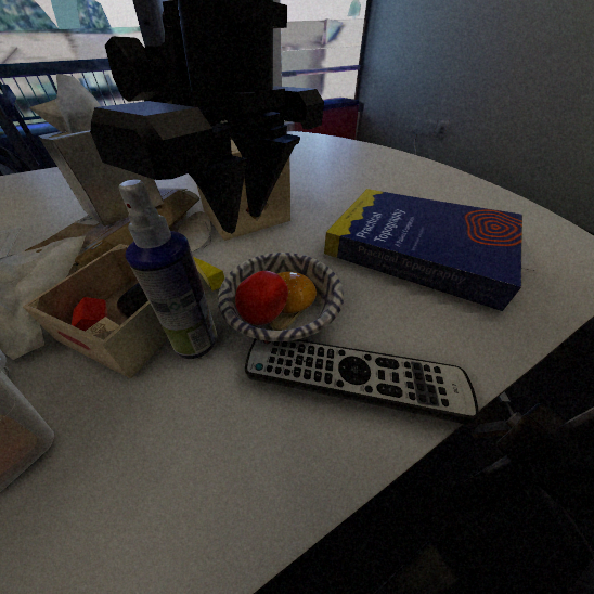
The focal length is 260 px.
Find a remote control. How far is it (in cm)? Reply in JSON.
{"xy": [347, 381], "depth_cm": 23.9}
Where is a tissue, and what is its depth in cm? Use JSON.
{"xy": [73, 89], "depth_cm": 38.1}
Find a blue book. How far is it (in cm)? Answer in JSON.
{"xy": [427, 243], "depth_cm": 36.2}
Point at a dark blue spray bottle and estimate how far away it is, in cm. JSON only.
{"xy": [186, 313], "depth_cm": 24.7}
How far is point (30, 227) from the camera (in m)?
0.555
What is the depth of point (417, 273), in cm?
35.2
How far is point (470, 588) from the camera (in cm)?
63.4
